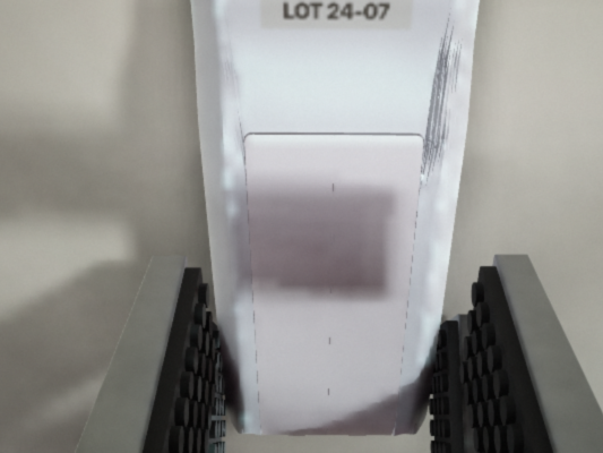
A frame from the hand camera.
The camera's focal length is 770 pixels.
The scene depth at pixel x=306, y=163 is 11.1 centimeters.
Depth comparison of pixel x=247, y=285 and pixel x=174, y=333: the farther is pixel x=247, y=285.
The distance between the lens and pixel x=392, y=99 is 10.7 centimeters.
The vector from pixel x=306, y=163 to pixel x=392, y=99 has a length of 1.5 centimeters.
From the lens, pixel x=455, y=93 is about 10.8 centimeters away.
The estimated depth of pixel x=490, y=365 from the camera is 9.0 centimeters.
